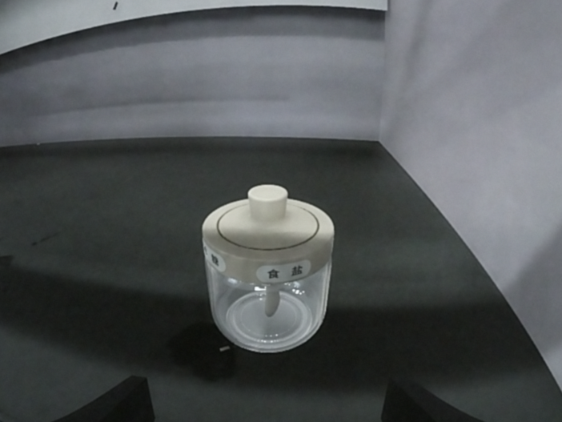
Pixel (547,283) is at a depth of 19 cm.
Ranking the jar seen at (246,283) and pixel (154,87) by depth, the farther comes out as pixel (154,87).
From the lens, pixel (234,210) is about 21 cm away.
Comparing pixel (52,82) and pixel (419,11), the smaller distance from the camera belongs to pixel (419,11).
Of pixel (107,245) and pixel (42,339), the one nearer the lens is pixel (42,339).
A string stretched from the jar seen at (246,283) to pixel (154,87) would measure 71 cm.
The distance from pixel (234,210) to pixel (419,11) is 46 cm.
